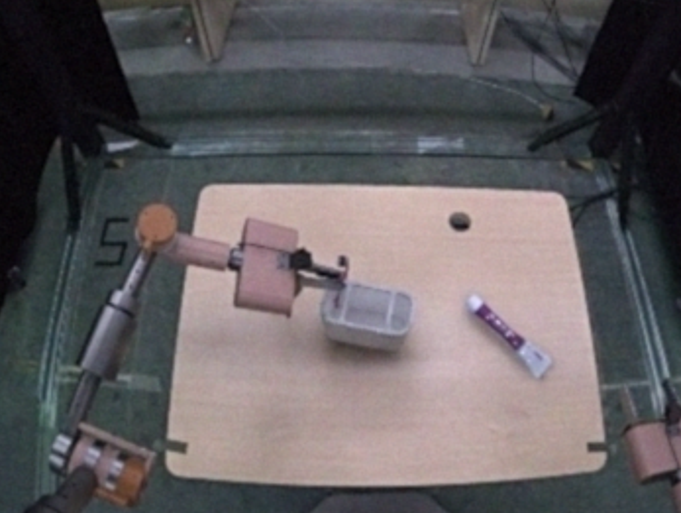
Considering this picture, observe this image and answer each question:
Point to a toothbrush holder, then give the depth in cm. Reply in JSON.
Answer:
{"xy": [369, 313], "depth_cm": 94.7}

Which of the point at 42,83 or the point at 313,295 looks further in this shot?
the point at 42,83

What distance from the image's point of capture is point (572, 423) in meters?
0.841

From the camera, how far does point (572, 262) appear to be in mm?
988

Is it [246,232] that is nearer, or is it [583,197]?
[246,232]

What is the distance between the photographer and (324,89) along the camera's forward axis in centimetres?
199.6

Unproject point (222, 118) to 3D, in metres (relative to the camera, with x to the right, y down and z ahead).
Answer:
(-0.469, -0.539, 1.936)

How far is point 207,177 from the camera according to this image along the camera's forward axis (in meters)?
1.810

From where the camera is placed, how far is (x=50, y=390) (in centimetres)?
143.6

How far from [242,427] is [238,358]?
12.7cm

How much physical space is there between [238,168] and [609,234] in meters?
1.379

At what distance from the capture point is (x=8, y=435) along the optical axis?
1.389 m

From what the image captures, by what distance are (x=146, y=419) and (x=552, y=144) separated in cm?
174.6

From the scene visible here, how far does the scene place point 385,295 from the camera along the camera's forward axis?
34.54 inches

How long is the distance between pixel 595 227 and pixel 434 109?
0.773 m

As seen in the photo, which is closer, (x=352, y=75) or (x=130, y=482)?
(x=130, y=482)

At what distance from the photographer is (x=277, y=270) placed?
760 millimetres

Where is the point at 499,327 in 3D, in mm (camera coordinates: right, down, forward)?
(290, 130, 898)
